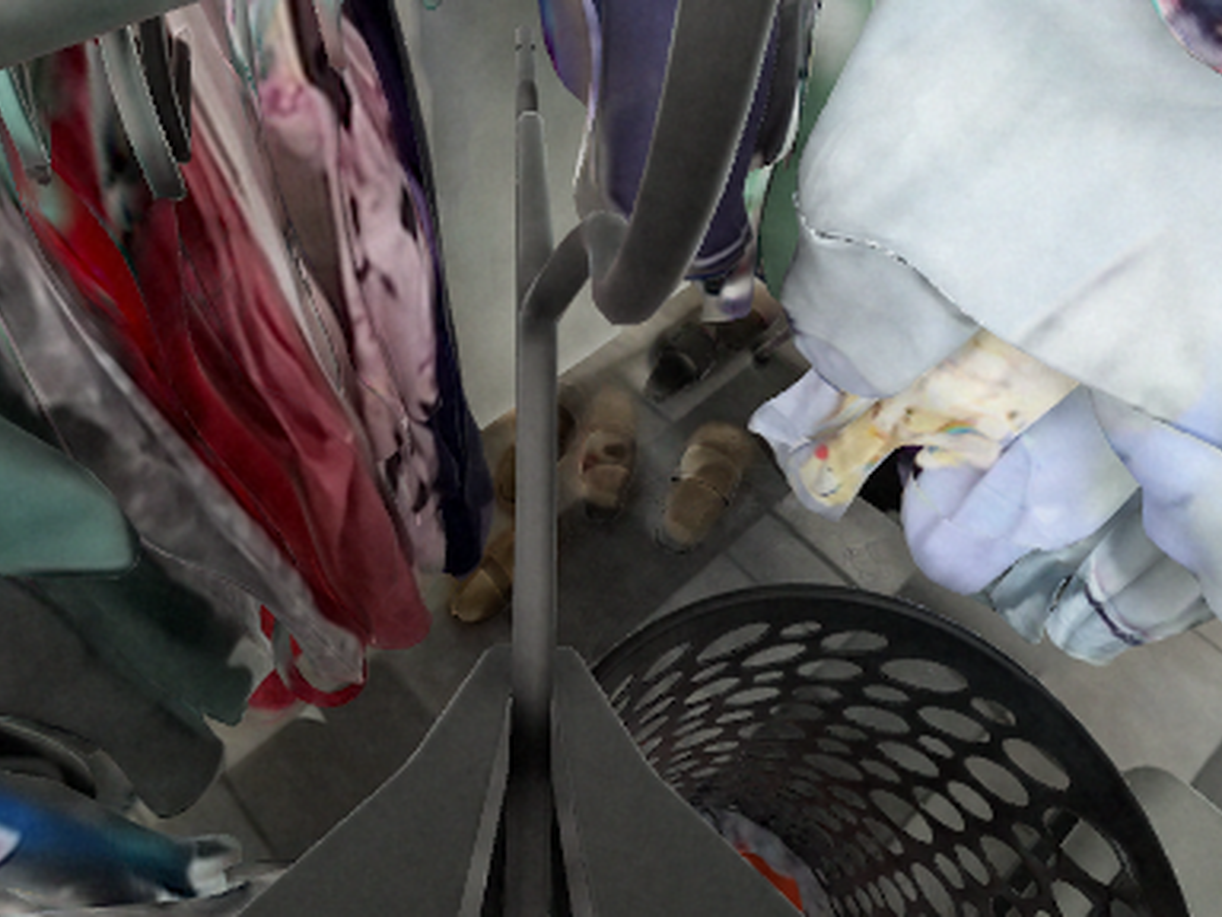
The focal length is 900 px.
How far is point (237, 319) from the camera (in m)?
0.47
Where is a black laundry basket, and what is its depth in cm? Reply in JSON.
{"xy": [1121, 816], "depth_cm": 59.0}
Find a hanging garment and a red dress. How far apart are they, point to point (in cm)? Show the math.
Hanging garment: at (373, 189), depth ≈ 46.7 cm
Red dress: at (262, 453), depth ≈ 48.4 cm
Offset across the image ≈ 15.1 cm
Depth offset = 48.4 − 46.7 = 1.7 cm
Total distance = √(offset across the image² + depth offset²) = √(15.1² + 1.7²) = 15.2 cm
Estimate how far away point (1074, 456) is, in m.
0.57
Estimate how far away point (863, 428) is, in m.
0.61
